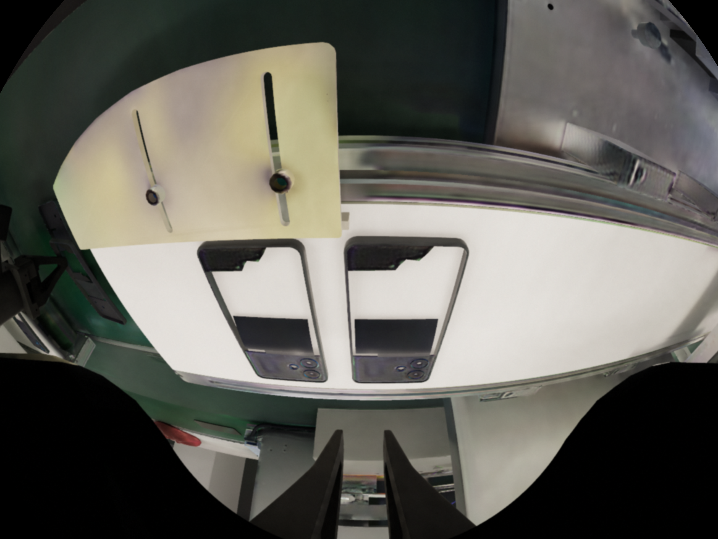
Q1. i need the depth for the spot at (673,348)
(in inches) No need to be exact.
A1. 11 inches.

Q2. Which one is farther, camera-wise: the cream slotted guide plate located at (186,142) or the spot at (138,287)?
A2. The spot at (138,287).

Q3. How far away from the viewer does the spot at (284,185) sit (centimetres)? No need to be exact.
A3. 13 centimetres.

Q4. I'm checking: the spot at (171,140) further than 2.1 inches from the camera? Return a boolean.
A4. True

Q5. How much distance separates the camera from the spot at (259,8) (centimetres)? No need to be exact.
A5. 15 centimetres.

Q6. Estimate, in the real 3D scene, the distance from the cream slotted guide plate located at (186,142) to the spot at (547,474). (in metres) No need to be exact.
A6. 0.16 metres.

